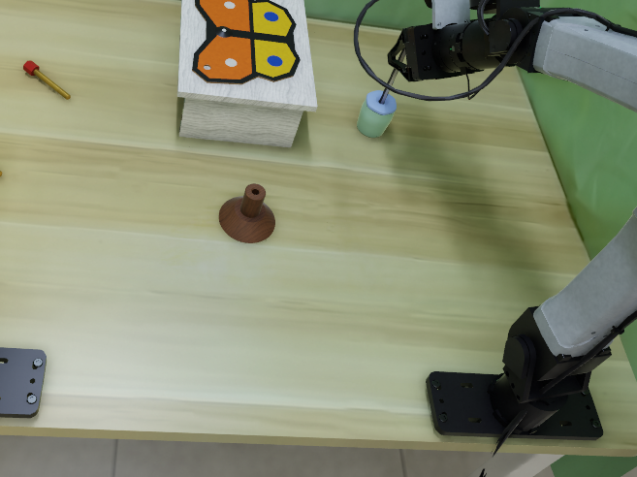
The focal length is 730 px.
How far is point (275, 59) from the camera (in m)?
1.00
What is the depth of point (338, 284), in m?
0.91
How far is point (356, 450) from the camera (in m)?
1.54
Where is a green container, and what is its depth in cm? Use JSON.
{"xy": [367, 117], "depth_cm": 106.2}
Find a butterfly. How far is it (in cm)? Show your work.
Pixel: (246, 27)
Edge pixels: (205, 34), (293, 36)
Span in the image = sqrt((293 - 205)^2 + (36 - 34)^2) = 88 px
Real span ≈ 12.7 cm
Depth = focal length * real span / span in the image = 730 * 12.7 / 88 = 105.4 cm
